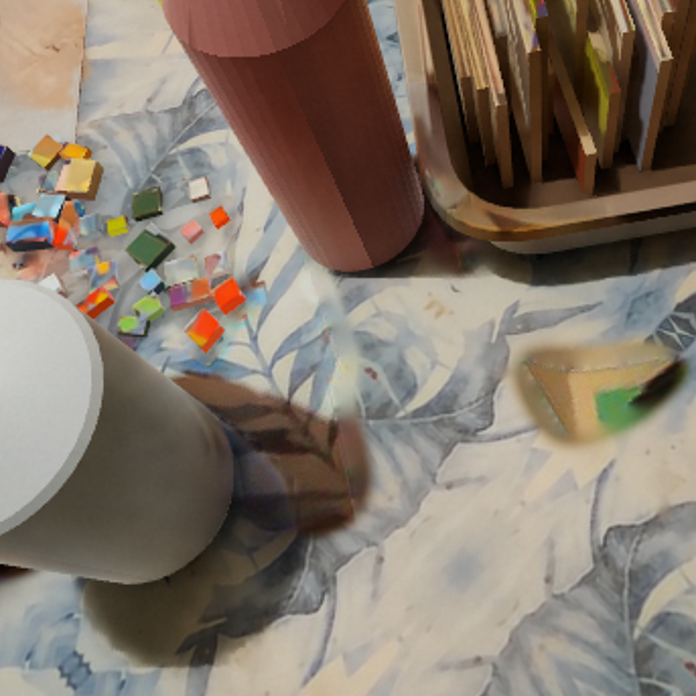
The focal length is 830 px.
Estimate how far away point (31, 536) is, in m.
0.299
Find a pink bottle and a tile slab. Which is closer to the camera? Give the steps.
Pink bottle: at (291, 7), depth ~ 30.2 cm
Tile slab: at (467, 106), depth ~ 47.3 cm
Comparison: 30.2 < 47.3
Closer: pink bottle
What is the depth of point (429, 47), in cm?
46.6
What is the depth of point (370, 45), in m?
0.351
